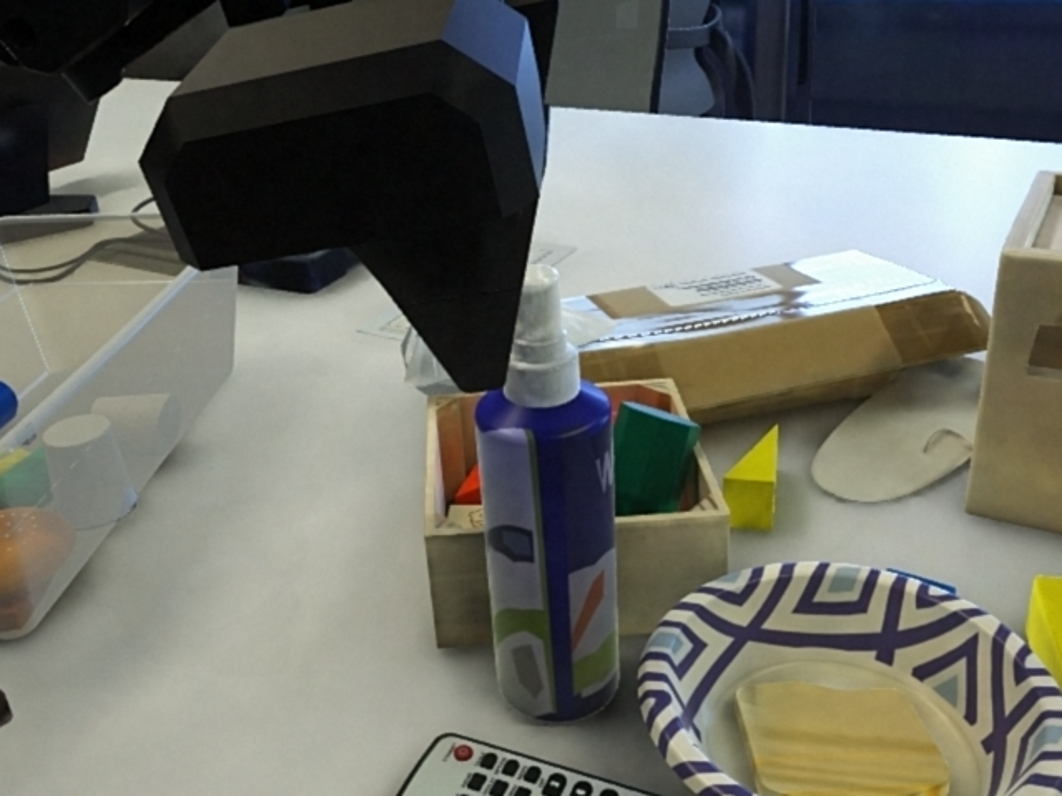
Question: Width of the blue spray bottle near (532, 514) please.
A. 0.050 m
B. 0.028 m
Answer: A

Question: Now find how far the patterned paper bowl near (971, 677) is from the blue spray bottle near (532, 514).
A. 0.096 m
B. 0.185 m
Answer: B

